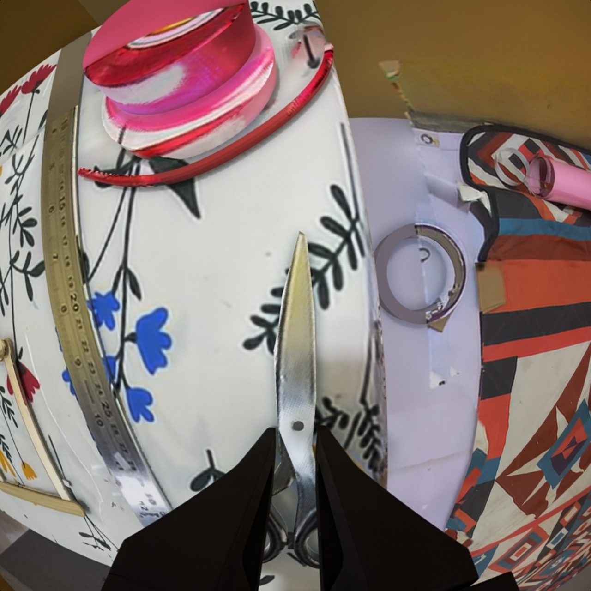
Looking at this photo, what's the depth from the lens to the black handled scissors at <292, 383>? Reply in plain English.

From where the picture was taken, the black handled scissors at <292, 383> are about 9.9 cm away.

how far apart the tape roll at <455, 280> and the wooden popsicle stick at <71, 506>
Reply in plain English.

Between the tape roll at <455, 280> and the wooden popsicle stick at <71, 506>, the distance is 39.2 cm.

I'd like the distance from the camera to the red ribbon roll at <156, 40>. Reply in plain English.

The red ribbon roll at <156, 40> lies at roughly 6.6 cm from the camera.

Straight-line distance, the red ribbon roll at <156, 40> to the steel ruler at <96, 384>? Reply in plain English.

The Euclidean distance from the red ribbon roll at <156, 40> to the steel ruler at <96, 384> measures 14.4 cm.

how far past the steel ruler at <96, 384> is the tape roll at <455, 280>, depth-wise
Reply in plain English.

Compared with the steel ruler at <96, 384>, the tape roll at <455, 280> is farther from the lens by 17.7 cm.

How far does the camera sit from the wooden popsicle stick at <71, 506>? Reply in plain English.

From the lens, the wooden popsicle stick at <71, 506> is about 10.6 cm away.

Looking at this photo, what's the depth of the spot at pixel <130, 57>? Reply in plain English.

Seen from the camera, the spot at pixel <130, 57> lies at a depth of 6.6 cm.

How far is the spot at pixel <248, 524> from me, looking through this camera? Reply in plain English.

The spot at pixel <248, 524> appears at a camera distance of 4.9 cm.

